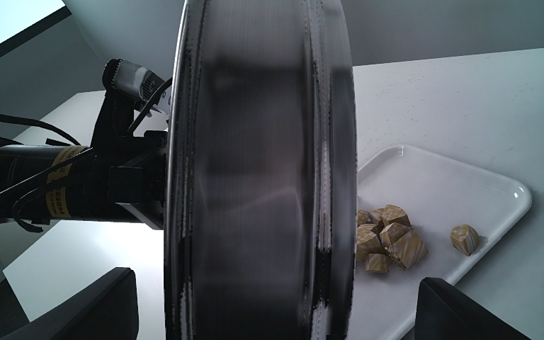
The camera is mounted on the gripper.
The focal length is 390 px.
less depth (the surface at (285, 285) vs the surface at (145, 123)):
the surface at (285, 285)
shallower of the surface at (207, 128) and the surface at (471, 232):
the surface at (207, 128)
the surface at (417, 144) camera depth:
0.510 m
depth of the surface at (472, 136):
0.474 m
